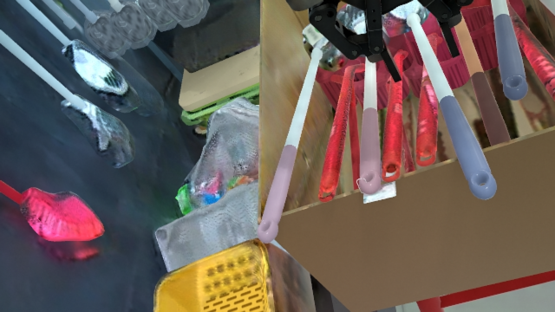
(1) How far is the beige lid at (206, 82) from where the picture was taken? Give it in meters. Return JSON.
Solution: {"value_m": 1.291}
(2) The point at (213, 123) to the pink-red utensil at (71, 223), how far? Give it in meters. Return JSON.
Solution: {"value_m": 0.381}
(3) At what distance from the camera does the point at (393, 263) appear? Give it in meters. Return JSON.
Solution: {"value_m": 0.621}
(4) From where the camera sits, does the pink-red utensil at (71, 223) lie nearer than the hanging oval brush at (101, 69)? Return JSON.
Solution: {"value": true}
